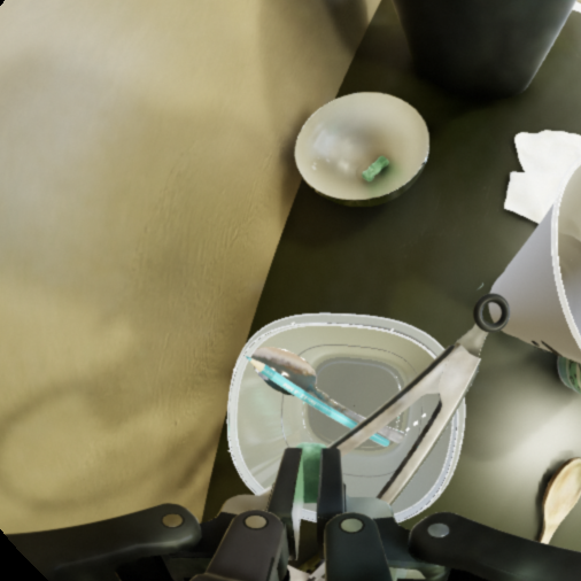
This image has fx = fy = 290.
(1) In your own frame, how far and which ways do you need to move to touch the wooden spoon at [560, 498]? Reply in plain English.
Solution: Relative to the gripper's fingertips, the wooden spoon at [560, 498] is positioned 23.9 cm right, 15.2 cm down and 8.3 cm forward.
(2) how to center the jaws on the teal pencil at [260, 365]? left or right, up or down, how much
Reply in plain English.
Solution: To aim the arm at the teal pencil at [260, 365], jog it 4.3 cm left and 1.5 cm up.
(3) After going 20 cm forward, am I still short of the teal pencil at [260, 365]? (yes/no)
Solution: no
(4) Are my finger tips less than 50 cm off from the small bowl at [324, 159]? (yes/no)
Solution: yes
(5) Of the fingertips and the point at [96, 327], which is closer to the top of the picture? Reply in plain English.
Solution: The point at [96, 327] is closer to the top edge than the fingertips.
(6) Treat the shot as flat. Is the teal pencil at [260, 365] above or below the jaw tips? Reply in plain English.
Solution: In the shot, the teal pencil at [260, 365] is above the jaw tips.
